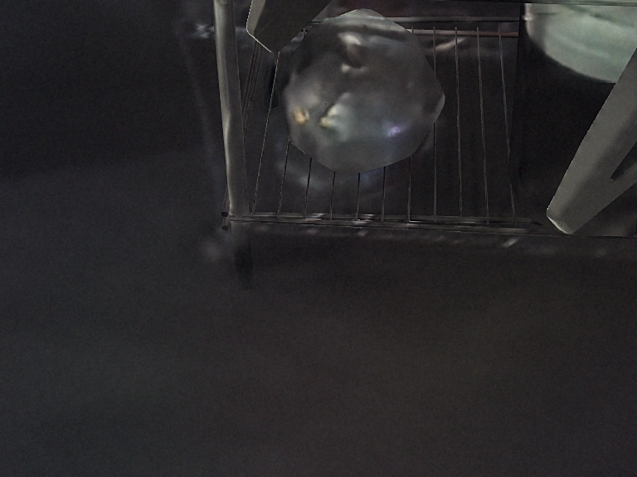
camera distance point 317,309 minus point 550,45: 0.8 feet
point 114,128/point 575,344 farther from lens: point 114,128
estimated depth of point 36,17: 6.7 feet
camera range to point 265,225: 5.4 feet
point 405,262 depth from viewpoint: 5.2 feet
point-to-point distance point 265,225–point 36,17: 2.2 feet
